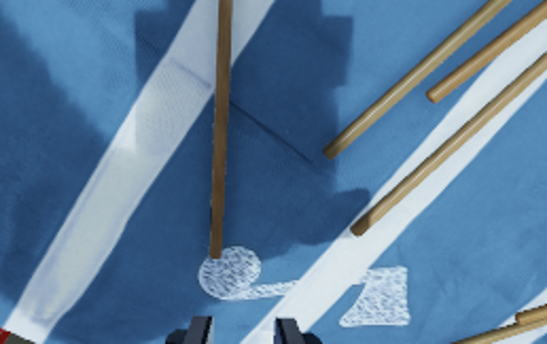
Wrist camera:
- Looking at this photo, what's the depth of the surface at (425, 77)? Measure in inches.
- About 9.0 in.
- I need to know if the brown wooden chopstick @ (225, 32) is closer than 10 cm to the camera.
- No.
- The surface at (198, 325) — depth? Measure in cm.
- About 13.6 cm.
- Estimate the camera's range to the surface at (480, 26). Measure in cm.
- About 22.1 cm.
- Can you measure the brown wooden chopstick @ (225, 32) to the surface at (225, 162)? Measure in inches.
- About 2.5 in.
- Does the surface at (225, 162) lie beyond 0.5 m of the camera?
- No.
